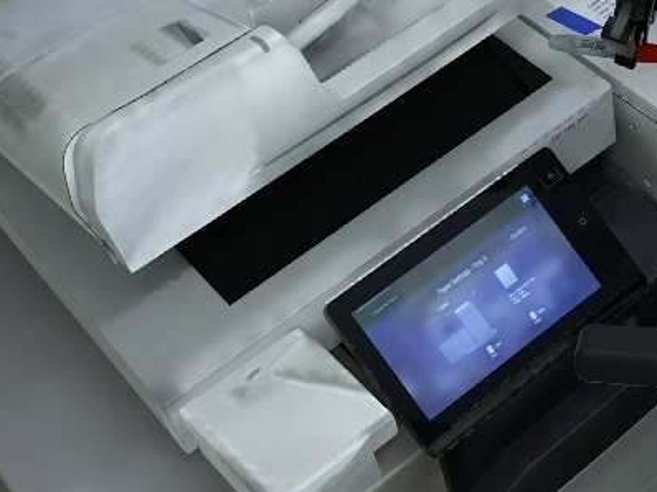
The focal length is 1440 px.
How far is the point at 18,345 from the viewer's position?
161.4cm

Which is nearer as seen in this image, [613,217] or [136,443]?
[136,443]

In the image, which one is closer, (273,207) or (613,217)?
(273,207)

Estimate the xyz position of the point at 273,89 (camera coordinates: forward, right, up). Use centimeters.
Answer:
(129.5, -4.9, 14.0)

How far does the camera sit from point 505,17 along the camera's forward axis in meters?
1.400

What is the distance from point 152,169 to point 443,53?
12.07 inches

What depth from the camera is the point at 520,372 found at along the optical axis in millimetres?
1398

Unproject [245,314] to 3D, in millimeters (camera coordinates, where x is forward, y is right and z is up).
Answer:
(1439, -82, -67)

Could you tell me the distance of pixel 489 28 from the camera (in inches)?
54.87

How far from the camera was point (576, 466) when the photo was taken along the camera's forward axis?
1.647 m

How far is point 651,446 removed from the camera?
175.5cm

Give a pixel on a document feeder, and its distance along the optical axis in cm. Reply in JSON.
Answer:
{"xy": [238, 53], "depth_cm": 127.7}

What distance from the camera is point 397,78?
1359mm

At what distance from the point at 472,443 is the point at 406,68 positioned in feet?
1.416

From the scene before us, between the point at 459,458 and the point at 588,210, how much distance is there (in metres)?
0.308

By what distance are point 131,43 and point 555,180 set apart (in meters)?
0.438

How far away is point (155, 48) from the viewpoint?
1.346 m
